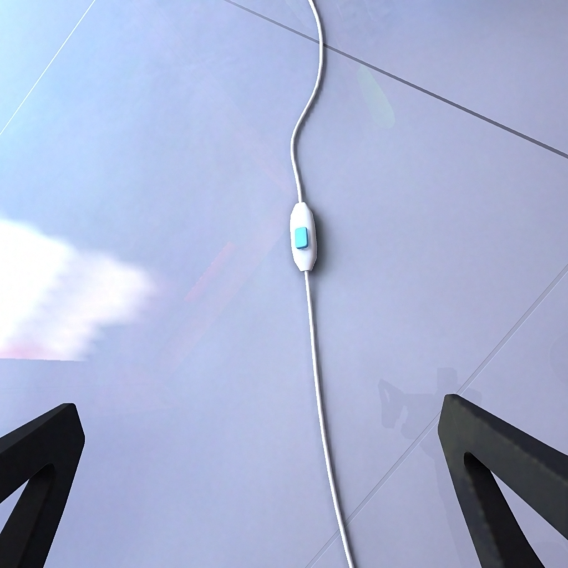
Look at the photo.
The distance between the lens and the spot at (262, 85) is 18.4 in.
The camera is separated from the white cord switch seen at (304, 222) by 15.5 in.
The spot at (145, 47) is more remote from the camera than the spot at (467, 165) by 7.8 in.
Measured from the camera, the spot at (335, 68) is 17.1 in away.
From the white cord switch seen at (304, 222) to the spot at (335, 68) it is 7.2 in.
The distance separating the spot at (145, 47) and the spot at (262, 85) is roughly 8.5 in.
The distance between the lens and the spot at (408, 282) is 14.1 in.
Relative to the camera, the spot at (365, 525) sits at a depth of 13.0 in.
